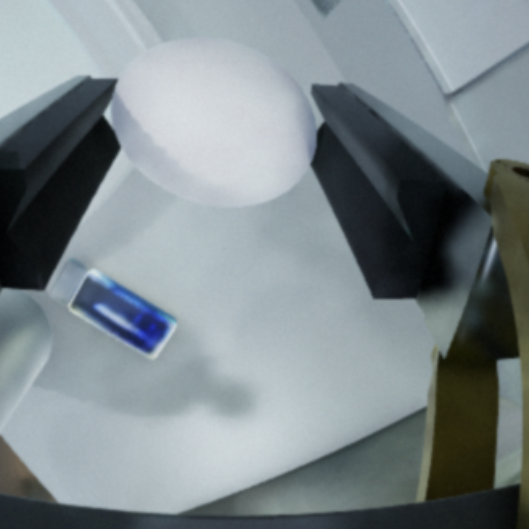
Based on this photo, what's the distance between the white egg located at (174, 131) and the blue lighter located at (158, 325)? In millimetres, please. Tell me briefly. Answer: Approximately 186 mm.
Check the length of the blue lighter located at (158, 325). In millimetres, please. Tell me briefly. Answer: Maybe 74 mm.
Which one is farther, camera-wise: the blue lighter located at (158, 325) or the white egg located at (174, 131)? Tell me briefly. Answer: That would be the blue lighter.
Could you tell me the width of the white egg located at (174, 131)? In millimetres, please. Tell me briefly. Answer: roughly 50 mm
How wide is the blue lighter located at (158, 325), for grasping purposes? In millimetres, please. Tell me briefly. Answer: Approximately 29 mm.
